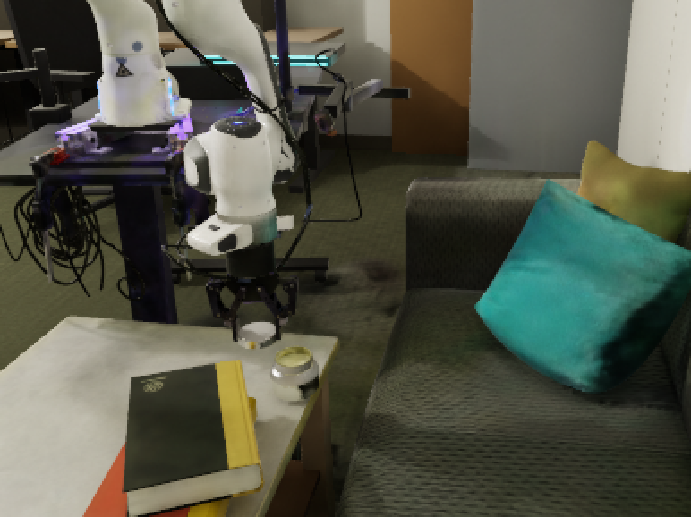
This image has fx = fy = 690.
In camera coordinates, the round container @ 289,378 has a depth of 111.1 centimetres.
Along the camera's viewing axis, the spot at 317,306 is 234.1 centimetres out.
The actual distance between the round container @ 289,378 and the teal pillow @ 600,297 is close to 52.1 centimetres.
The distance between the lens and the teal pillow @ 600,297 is 110.9 centimetres.
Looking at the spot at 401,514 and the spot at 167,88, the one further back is the spot at 167,88.
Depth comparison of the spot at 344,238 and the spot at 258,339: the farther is the spot at 344,238.
